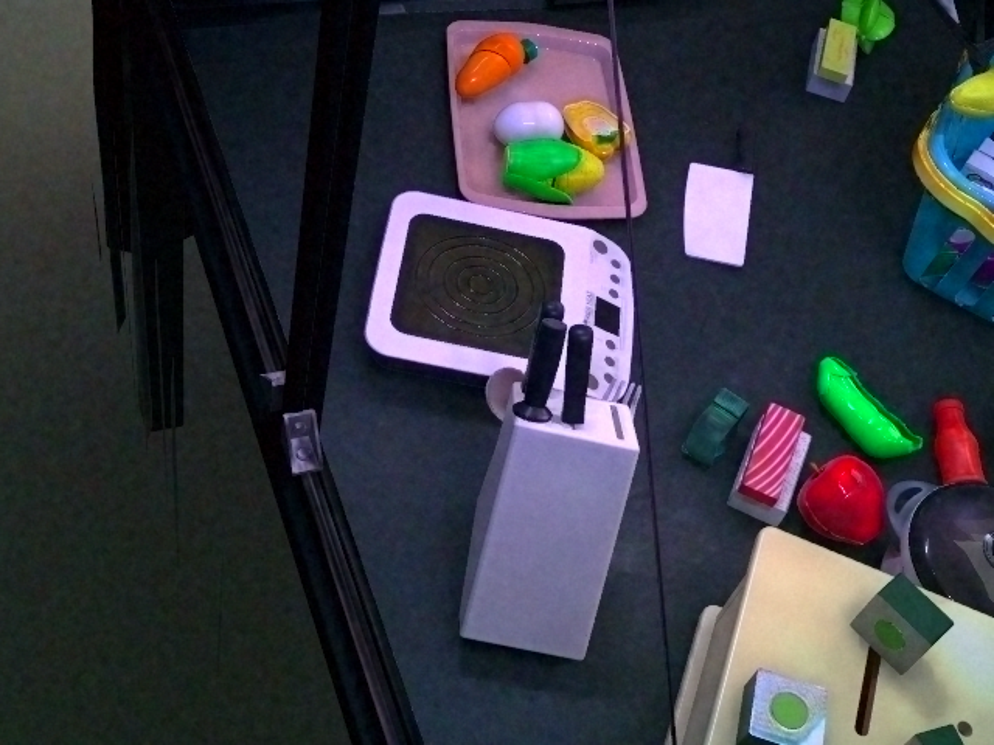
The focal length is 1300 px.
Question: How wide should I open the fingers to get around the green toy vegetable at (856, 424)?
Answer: 2.6 cm

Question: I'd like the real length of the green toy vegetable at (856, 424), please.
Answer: 8.1 cm

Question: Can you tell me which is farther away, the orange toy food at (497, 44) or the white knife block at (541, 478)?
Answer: the orange toy food

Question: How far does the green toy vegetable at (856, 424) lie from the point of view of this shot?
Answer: 90.4 cm

